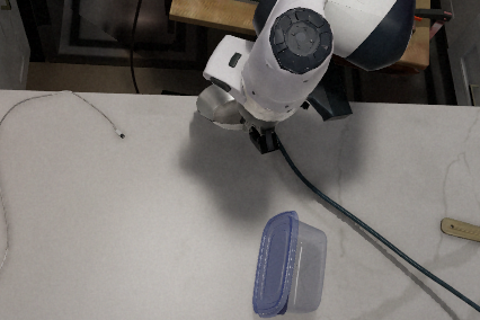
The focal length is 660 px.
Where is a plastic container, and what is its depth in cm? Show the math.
Pixel: (275, 275)
Edge pixels: (267, 318), (284, 210)
Size in the image = √((284 - 267)² + (318 - 210)²) = 109 px
Real size ≈ 16.1 cm
Distance from the camera = focal length · real size / size in the image = 660 · 16.1 / 109 = 97.5 cm
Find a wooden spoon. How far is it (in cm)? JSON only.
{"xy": [467, 232], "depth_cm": 112.9}
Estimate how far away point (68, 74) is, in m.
2.136
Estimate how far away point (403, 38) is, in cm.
76.0
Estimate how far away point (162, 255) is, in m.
1.040
